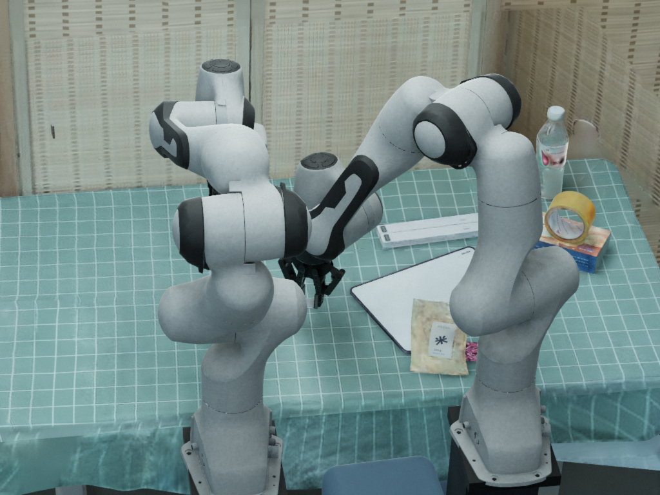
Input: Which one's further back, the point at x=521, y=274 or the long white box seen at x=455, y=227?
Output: The long white box seen at x=455, y=227
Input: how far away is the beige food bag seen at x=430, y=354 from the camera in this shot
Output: Around 3.91 meters
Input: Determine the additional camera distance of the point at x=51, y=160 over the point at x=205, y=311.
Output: Around 0.92 meters
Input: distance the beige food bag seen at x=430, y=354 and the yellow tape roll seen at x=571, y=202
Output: Around 0.48 meters
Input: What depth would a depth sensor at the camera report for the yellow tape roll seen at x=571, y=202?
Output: Around 4.13 meters
